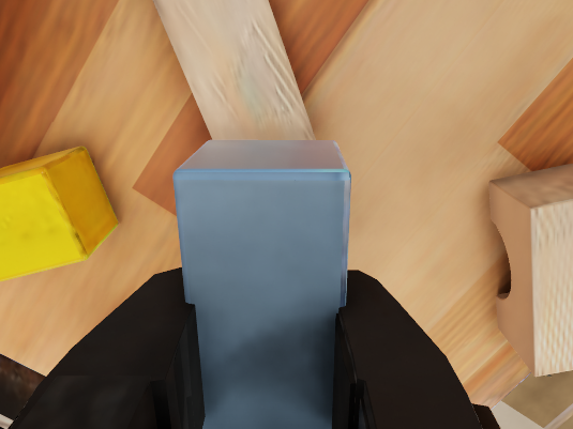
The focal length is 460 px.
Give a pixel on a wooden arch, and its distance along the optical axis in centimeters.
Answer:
[542, 229], 13.1 centimeters

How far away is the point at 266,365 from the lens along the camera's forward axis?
0.086 m

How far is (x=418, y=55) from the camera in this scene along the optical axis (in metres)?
0.143

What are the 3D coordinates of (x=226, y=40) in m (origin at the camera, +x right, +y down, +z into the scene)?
(-0.016, -0.047, 0.127)

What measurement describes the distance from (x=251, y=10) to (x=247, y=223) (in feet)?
0.241

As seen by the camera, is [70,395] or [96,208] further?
[96,208]

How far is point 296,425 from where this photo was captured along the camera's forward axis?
9.1 centimetres

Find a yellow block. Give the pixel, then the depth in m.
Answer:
[58,190], 0.128 m

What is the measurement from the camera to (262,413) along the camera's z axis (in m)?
0.090

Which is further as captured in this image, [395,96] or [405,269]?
[405,269]

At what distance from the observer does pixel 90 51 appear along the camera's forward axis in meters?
0.142

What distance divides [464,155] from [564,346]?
0.069 metres

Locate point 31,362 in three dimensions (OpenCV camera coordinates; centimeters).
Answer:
(-10.0, 5.8, 18.1)

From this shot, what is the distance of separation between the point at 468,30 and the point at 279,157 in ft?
0.303

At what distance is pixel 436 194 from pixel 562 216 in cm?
4.0

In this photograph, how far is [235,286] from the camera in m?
0.081

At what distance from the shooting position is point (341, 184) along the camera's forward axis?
0.244ft

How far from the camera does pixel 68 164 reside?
5.40 inches

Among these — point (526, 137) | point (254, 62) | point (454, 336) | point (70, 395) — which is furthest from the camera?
point (454, 336)
